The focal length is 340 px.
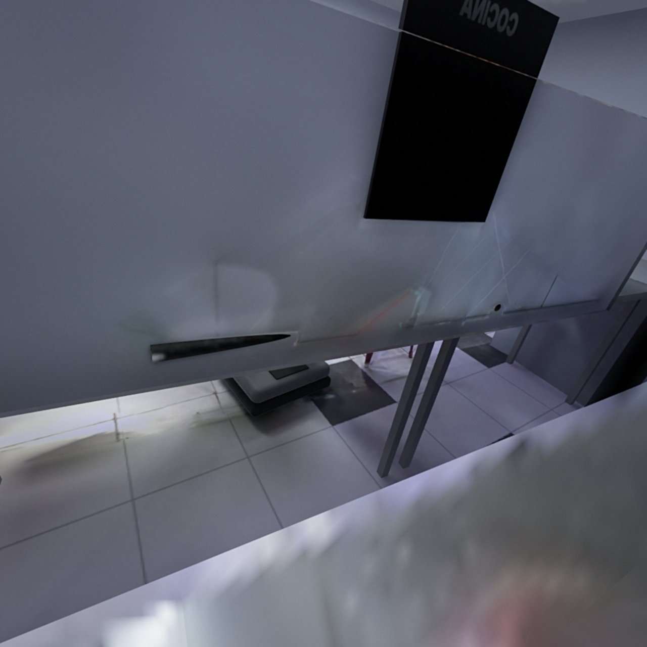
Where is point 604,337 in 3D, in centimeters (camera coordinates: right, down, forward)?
(165.8, 8.2, 201.7)

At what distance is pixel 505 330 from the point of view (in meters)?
2.576

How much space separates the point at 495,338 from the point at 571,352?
53.9 cm

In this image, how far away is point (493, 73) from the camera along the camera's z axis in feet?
2.299

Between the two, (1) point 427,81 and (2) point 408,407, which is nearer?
(1) point 427,81

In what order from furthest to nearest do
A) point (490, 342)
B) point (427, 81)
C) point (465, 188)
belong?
point (490, 342) → point (465, 188) → point (427, 81)

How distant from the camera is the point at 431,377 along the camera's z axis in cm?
131.8

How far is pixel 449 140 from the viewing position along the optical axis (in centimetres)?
73.4

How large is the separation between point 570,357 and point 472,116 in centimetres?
204.4

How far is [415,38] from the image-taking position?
0.600 meters

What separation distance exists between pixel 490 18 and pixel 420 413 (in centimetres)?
120.8

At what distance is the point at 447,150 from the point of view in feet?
2.440

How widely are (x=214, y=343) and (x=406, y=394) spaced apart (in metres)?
0.798

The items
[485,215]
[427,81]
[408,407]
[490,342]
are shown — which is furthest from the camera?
[490,342]

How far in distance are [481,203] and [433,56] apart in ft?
1.193

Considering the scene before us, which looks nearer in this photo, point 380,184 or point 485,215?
point 380,184

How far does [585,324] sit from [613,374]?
0.350m

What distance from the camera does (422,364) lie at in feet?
3.918

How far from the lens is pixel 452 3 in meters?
0.599

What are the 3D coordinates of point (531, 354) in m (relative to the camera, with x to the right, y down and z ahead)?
(1.469, 0.216, 2.418)

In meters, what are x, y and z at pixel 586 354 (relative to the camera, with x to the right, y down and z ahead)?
(1.623, 0.189, 2.111)

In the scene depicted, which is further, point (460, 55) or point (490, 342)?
point (490, 342)

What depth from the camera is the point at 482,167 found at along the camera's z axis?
0.811 meters
